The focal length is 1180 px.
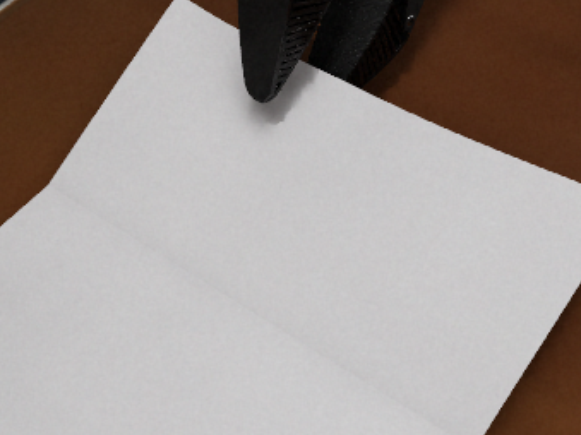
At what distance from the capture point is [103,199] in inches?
18.97

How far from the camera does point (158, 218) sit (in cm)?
47.0

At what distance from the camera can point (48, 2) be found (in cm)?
57.8

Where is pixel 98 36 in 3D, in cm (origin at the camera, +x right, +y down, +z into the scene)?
(-9.0, -8.5, 55.7)

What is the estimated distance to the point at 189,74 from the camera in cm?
49.0

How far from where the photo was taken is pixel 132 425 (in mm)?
414

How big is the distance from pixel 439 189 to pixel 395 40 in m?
0.086

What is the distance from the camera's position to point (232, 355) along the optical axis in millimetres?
429

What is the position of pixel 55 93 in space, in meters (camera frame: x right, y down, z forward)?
(-0.106, -0.056, 0.534)

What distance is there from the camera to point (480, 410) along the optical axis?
399 millimetres

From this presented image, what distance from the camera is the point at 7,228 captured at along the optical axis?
480 millimetres

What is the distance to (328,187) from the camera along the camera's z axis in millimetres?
449

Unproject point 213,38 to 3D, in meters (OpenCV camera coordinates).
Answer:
(-0.032, -0.074, 0.492)
